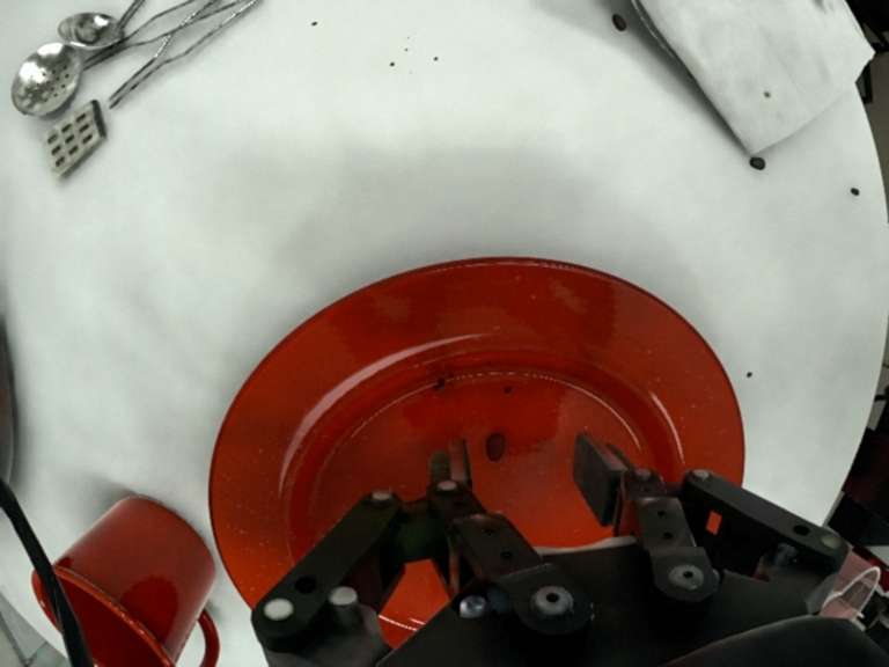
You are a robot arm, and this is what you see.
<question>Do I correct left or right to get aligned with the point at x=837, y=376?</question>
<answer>right</answer>
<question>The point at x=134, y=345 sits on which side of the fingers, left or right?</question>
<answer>left</answer>
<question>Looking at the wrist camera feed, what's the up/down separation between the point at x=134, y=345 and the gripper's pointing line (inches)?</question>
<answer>up 1.6 inches</answer>
